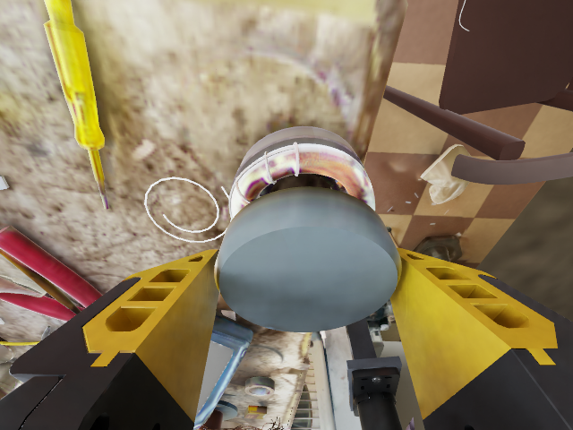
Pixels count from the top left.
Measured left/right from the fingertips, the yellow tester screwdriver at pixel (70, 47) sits 4.5 inches left.
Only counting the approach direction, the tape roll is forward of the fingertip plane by 2.4 inches.
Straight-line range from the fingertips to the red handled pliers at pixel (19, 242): 9.6 inches.
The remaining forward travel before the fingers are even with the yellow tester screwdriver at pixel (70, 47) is 2.3 inches.
